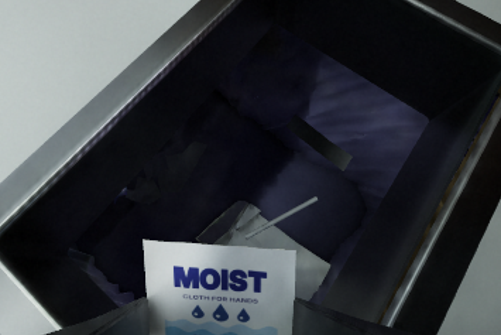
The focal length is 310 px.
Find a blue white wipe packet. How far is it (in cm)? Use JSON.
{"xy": [186, 297], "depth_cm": 10.5}
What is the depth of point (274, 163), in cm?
53.2
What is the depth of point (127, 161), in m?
0.204
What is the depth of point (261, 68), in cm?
45.6
